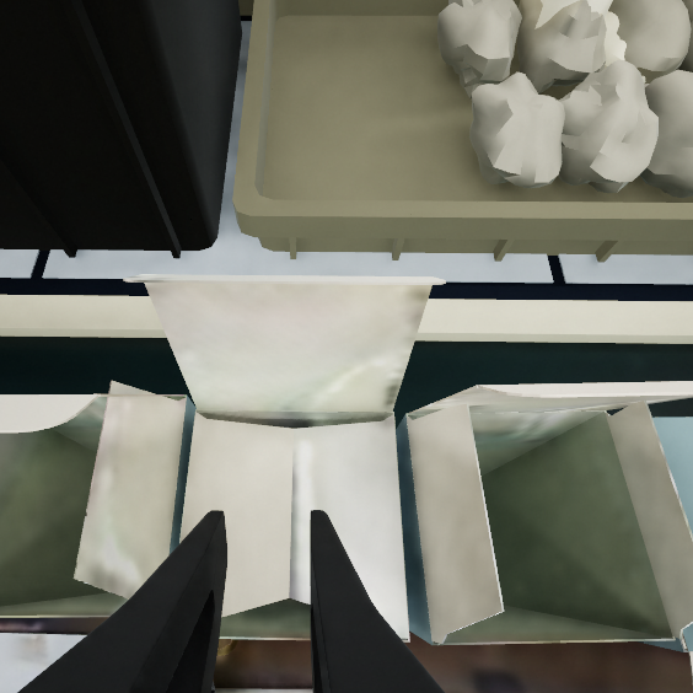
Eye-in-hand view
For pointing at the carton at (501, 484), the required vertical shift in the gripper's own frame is down.
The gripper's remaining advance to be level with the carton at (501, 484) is 11.9 cm.
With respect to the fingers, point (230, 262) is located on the left.
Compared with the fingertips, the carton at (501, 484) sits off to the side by 11.1 cm to the right.
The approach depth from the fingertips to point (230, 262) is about 30.2 cm.
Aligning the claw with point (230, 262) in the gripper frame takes 5.4 cm to the left and 2.0 cm down.
